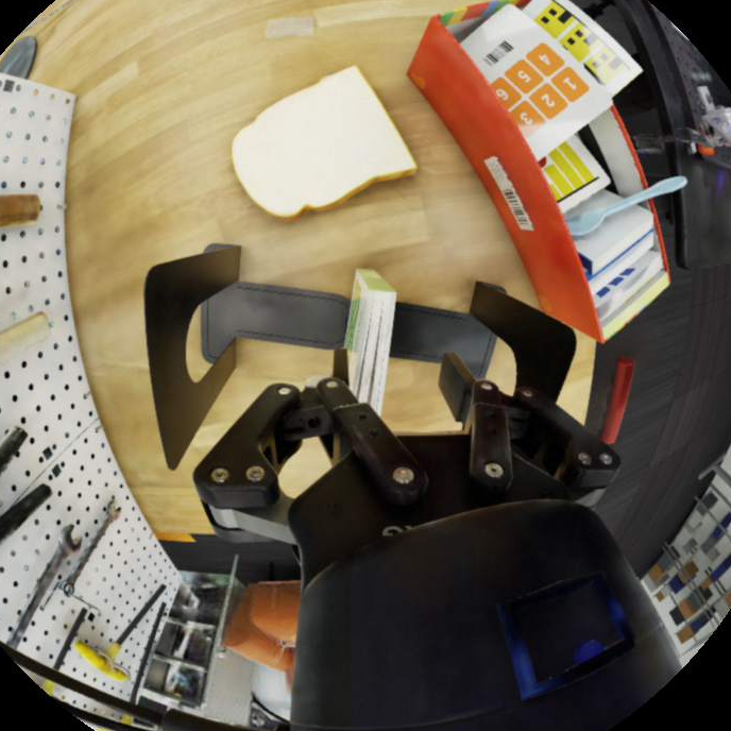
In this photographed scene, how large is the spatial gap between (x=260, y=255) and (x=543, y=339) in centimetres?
22.7

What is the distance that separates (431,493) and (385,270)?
218 millimetres

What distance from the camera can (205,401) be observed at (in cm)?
20.8

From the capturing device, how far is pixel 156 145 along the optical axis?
19.5 centimetres

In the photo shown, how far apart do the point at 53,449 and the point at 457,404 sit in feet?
1.323

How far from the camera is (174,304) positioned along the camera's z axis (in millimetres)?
139

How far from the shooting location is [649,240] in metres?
0.172

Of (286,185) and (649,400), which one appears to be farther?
(649,400)

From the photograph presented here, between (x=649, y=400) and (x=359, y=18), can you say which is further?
(x=649, y=400)

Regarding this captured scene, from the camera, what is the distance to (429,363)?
0.995ft

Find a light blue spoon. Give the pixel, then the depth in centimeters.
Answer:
[592,220], 17.9 centimeters

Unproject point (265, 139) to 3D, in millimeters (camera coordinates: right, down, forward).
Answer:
(-77, -176, 194)

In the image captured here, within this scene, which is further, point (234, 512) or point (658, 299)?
point (658, 299)

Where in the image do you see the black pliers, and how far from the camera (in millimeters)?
(15, 442), 146 millimeters

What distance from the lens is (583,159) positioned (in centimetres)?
18.1

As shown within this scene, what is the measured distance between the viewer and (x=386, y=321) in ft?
0.562

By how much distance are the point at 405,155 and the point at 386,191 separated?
0.037 metres

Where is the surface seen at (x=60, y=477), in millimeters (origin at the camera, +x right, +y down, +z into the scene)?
(-344, 135, 223)

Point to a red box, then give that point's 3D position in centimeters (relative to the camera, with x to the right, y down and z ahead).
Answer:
(493, 151), at (9.5, -15.3, 18.0)

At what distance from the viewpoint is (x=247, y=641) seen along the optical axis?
1075 millimetres
